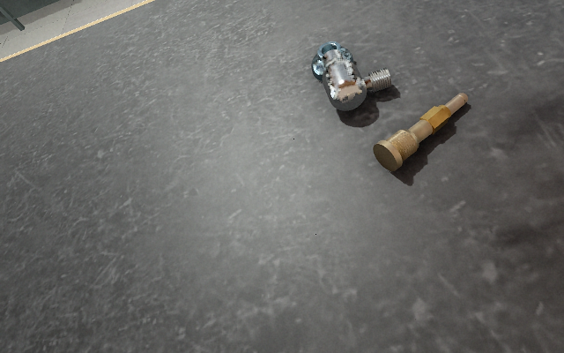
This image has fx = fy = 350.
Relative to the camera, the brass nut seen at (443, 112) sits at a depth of 0.258 m.
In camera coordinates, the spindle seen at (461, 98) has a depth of 0.266 m.
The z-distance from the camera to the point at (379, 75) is 0.290 m.
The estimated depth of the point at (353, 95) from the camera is 0.280 m.
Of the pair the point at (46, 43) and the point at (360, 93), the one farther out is the point at (46, 43).
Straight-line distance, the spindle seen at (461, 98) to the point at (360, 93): 0.075 m.
